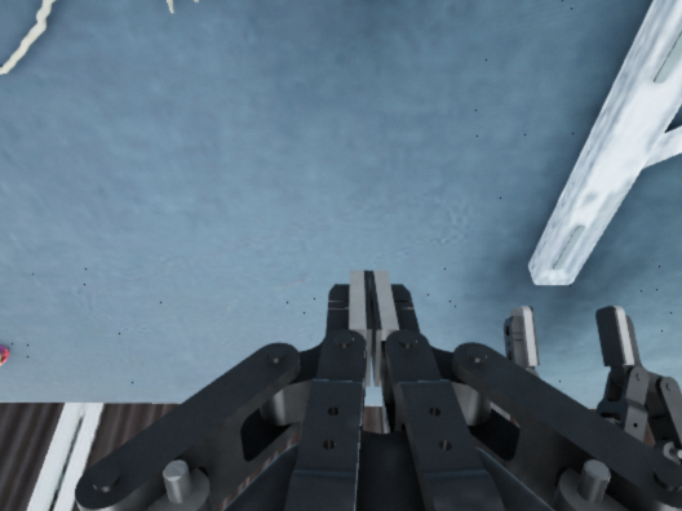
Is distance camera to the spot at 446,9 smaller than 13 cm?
no

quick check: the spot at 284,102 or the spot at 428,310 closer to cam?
the spot at 284,102

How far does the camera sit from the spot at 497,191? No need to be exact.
about 31 cm

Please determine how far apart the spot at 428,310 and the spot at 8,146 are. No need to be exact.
about 31 cm

